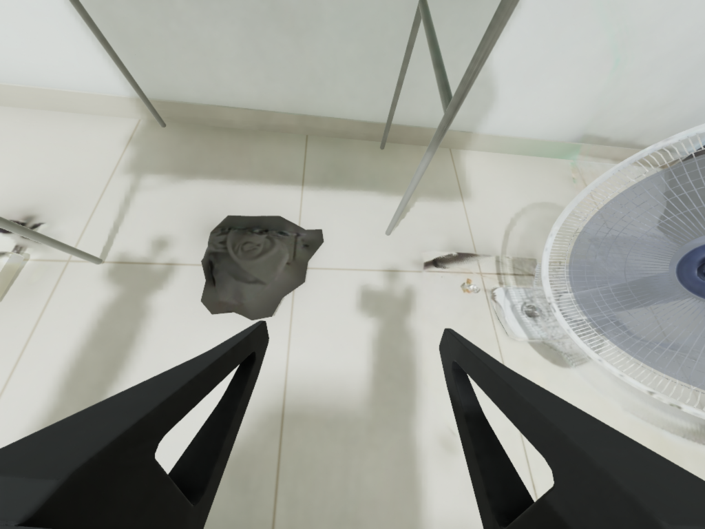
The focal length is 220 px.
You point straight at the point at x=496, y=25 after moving 0.163 m right and 0.217 m up.
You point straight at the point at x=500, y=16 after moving 0.164 m right and 0.223 m up.
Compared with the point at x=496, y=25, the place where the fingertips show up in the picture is lower.
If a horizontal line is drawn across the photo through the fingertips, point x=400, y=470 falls below it.
